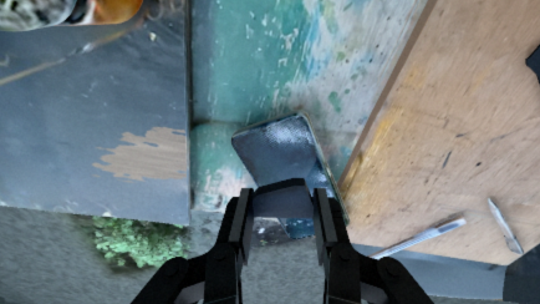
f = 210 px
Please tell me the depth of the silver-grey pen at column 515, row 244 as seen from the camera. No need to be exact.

About 0.26 m.

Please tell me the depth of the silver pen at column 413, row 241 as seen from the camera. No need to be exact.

About 0.27 m.

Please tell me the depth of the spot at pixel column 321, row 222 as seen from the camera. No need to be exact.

About 0.11 m.

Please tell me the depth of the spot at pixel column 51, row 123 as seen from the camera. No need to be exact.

About 0.20 m.

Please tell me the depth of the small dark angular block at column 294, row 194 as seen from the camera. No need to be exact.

About 0.12 m.

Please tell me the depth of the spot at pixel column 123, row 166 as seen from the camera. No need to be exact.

About 0.23 m.

